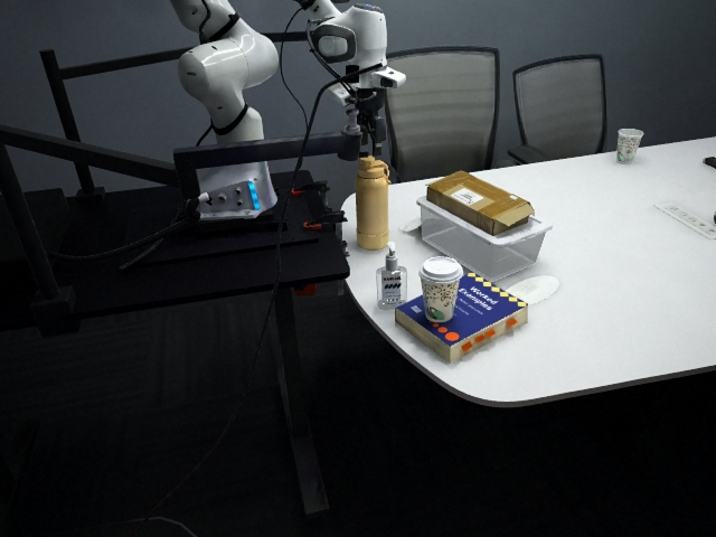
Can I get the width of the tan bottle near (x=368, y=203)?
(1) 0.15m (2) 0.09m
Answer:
(2) 0.09m
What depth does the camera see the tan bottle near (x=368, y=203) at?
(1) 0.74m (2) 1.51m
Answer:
(2) 1.51m
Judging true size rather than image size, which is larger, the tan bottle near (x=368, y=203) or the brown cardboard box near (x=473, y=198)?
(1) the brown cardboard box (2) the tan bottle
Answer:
(1) the brown cardboard box
